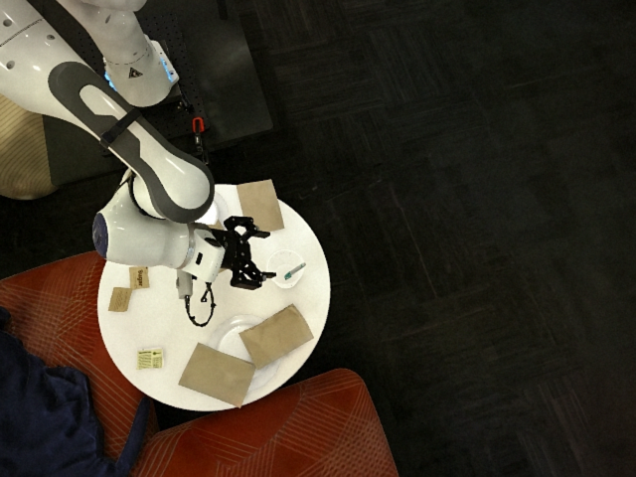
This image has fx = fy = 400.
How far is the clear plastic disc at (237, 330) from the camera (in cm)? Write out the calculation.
Real size ≈ 10.5 cm
Opposite edges: (230, 354), (243, 314)
Apparent size = √((243 − 230)² + (354 − 314)²) = 42 px
Depth = focal length × real size ÷ apparent size = 400 × 10.5 ÷ 42 = 100.0 cm
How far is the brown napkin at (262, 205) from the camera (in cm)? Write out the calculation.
Real size ≈ 10.3 cm
Opposite edges: (242, 211), (278, 202)
Apparent size = √((278 − 242)² + (211 − 202)²) = 37 px
Depth = focal length × real size ÷ apparent size = 400 × 10.3 ÷ 37 = 111.4 cm
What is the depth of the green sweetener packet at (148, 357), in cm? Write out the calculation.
Real size ≈ 6.2 cm
Opposite edges: (137, 358), (162, 357)
Apparent size = √((162 − 137)² + (358 − 357)²) = 25 px
Depth = focal length × real size ÷ apparent size = 400 × 6.2 ÷ 25 = 99.2 cm
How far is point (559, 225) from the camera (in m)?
1.957
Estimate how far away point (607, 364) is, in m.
1.759
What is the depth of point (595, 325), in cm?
181.0
